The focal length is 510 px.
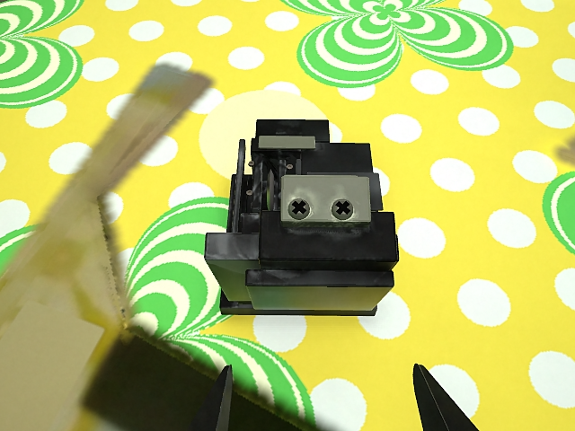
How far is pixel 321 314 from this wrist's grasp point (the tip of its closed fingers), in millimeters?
127

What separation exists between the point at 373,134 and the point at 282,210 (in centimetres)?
19.9

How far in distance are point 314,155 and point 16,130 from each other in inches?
7.87

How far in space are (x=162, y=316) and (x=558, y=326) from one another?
193mm

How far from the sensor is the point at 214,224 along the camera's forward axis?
0.917ft

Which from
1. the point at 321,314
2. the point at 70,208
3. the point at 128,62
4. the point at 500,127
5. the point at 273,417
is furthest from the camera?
the point at 128,62

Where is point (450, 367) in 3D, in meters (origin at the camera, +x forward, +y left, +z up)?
(0.234, -0.075, -0.070)

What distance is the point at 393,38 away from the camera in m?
0.377

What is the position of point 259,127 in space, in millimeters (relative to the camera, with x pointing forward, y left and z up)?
(263, 15, 46)

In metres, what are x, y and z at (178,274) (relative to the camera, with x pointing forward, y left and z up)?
(0.261, 0.056, -0.030)

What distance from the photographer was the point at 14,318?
0.810 ft

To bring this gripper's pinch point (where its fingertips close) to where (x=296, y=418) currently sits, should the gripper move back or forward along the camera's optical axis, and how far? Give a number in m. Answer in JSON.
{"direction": "forward", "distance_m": 0.101}

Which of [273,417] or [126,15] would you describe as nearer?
[273,417]

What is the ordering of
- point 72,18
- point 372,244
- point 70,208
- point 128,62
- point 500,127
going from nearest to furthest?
point 372,244
point 70,208
point 500,127
point 128,62
point 72,18

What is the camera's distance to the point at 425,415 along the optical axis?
4.32 inches

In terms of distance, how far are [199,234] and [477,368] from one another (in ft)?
0.507

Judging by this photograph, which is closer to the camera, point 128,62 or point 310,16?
point 128,62

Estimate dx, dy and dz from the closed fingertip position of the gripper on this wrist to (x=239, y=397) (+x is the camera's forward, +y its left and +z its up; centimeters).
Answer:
(10.6, 3.0, -4.5)

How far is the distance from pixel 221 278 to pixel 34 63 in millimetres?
277

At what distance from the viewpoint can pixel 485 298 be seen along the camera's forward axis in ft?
0.834

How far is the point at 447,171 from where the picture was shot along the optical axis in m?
0.302

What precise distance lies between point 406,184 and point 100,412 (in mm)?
199

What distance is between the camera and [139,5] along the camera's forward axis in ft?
1.310

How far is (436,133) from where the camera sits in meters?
0.320

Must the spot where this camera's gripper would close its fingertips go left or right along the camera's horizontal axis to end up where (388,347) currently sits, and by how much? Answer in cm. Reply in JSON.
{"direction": "right", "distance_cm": 3.9}

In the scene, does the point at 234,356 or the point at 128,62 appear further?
the point at 128,62

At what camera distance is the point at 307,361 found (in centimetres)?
23.5
